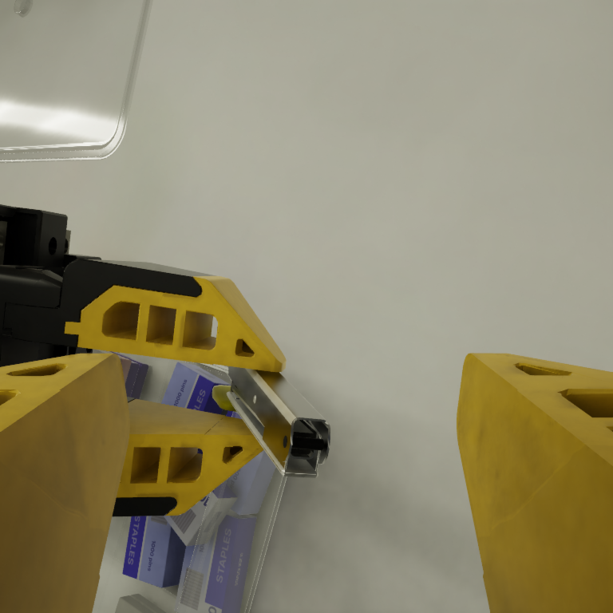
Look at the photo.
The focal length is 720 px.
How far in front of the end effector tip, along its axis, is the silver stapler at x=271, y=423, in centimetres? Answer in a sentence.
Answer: The forward distance from the fingertips along the gripper's pointing direction to the silver stapler at x=271, y=423 is 7.2 centimetres.
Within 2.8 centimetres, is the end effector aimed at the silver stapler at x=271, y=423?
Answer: no
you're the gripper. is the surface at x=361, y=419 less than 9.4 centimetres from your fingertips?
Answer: no
